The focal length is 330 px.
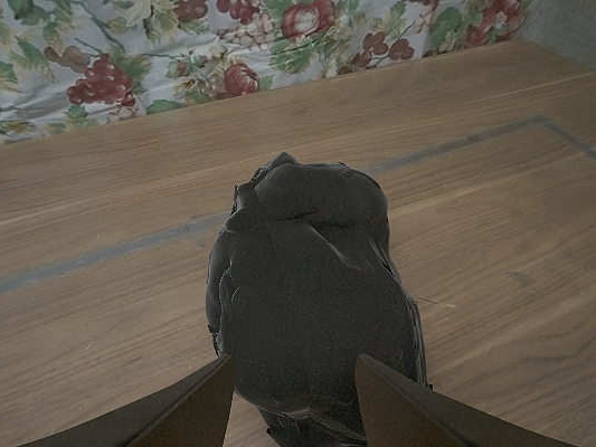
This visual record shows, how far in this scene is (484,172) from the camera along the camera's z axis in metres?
0.473

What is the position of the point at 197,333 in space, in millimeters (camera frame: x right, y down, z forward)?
(-100, 109, 322)

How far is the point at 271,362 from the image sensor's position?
0.187 metres

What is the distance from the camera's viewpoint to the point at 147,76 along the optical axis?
52.0 cm

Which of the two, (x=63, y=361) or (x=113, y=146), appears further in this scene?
(x=113, y=146)

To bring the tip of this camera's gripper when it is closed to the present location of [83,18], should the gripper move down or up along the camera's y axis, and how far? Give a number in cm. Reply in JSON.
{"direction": "up", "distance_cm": 31.1}

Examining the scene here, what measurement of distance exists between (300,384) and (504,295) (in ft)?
0.910

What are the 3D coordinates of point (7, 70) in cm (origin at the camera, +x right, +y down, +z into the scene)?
(-38.3, -20.1, 42.6)

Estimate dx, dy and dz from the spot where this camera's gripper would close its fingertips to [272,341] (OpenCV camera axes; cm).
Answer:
(-1.4, 2.1, 7.9)

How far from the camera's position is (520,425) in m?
0.280

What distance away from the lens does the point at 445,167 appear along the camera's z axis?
18.87 inches

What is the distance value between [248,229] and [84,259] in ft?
0.774

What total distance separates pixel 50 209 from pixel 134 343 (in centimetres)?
23.3

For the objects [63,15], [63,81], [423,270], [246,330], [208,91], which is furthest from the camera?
[208,91]

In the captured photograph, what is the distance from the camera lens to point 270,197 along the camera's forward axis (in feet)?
0.871

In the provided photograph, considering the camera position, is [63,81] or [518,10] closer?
[63,81]

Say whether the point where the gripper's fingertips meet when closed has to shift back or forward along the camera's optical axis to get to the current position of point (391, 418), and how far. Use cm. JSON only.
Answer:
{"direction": "back", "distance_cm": 3.7}

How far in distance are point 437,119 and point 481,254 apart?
0.271 metres

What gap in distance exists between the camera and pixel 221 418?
0.092 m

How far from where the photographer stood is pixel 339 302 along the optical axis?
208mm

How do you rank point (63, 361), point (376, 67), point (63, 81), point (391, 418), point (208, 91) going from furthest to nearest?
point (376, 67)
point (208, 91)
point (63, 81)
point (63, 361)
point (391, 418)

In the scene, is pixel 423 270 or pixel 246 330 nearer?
pixel 246 330

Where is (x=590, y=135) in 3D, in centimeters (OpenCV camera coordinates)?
(47.1, -14.1, 53.1)

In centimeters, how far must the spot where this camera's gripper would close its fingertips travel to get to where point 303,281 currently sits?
9.6

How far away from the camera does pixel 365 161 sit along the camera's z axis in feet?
1.589

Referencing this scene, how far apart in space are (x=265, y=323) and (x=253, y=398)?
45 millimetres

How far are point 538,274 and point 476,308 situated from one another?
0.093 meters
